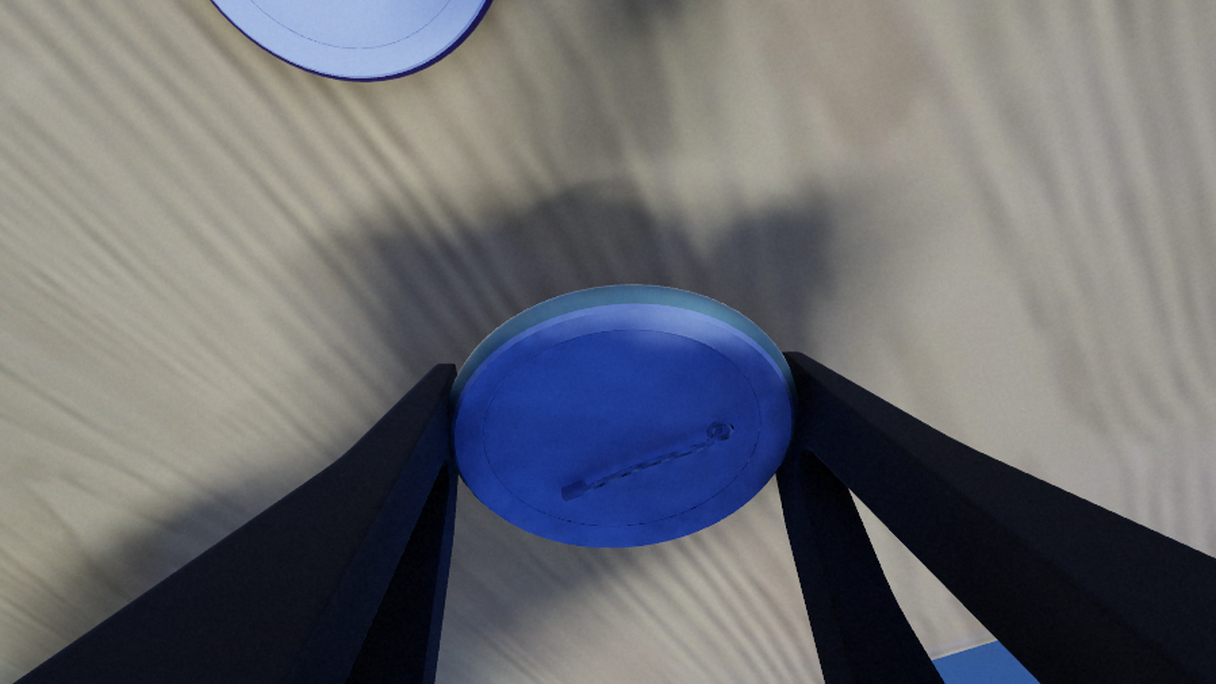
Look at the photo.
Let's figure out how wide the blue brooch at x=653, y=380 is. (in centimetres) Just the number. 4.8
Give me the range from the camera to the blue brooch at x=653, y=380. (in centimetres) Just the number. 9.3
